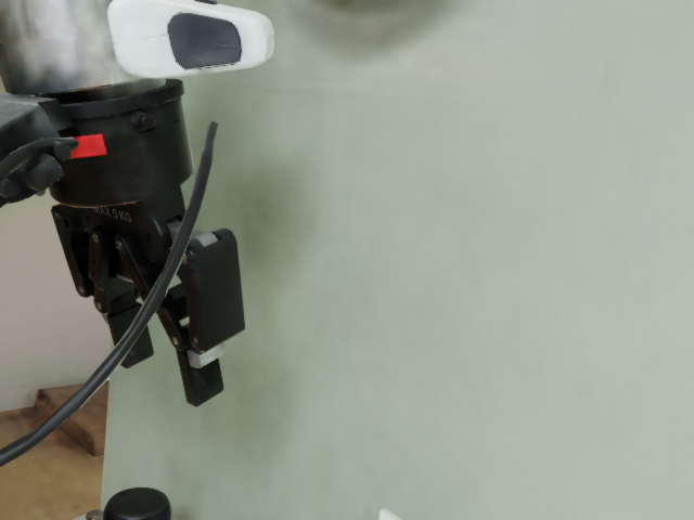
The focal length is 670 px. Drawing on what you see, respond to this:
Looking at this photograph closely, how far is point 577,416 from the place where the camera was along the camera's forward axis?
31.1 centimetres

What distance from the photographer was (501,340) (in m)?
0.342

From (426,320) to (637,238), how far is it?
130mm

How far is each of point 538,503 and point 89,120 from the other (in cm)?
28.2

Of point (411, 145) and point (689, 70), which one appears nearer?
point (689, 70)

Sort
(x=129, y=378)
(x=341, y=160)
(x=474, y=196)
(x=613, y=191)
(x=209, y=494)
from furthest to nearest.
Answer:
(x=129, y=378) → (x=209, y=494) → (x=341, y=160) → (x=474, y=196) → (x=613, y=191)

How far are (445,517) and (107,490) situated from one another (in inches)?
20.06

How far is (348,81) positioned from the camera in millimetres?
422

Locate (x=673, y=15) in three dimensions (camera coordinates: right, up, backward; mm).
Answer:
(133, 99, -271)

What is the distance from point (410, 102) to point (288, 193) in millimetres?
128

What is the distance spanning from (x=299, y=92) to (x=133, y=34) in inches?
7.19

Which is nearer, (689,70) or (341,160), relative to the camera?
(689,70)

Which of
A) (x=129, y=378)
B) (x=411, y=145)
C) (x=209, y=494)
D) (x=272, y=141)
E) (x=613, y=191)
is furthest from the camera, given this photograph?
(x=129, y=378)

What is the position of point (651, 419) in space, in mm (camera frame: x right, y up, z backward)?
(130, -68, -285)

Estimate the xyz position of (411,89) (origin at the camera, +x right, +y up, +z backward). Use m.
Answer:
(0.037, 0.098, -0.382)

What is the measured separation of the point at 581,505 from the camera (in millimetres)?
312

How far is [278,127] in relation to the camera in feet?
1.581

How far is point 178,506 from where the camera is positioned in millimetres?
625

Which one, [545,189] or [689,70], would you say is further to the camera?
[545,189]

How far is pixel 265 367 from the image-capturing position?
508 mm

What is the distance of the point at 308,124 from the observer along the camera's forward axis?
1.493 ft

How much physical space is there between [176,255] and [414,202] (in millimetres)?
199

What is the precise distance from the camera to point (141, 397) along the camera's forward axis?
0.682 meters
